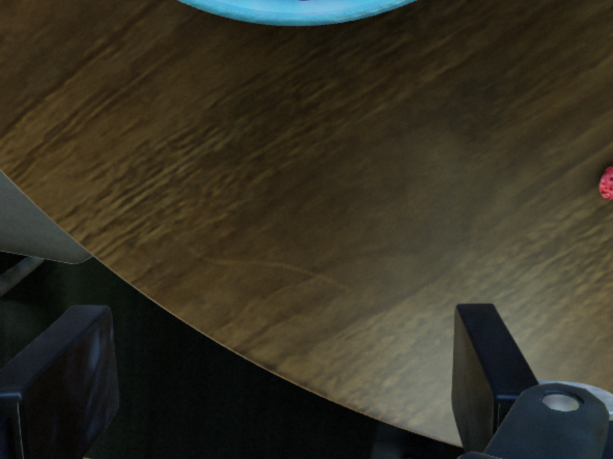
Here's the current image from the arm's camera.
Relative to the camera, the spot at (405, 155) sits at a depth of 27.0 centimeters.
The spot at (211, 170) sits 28.7 centimeters from the camera.
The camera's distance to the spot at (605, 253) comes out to 26.2 centimeters.
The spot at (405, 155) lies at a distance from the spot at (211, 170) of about 7.6 centimeters.
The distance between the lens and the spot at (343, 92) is 27.0 centimeters.
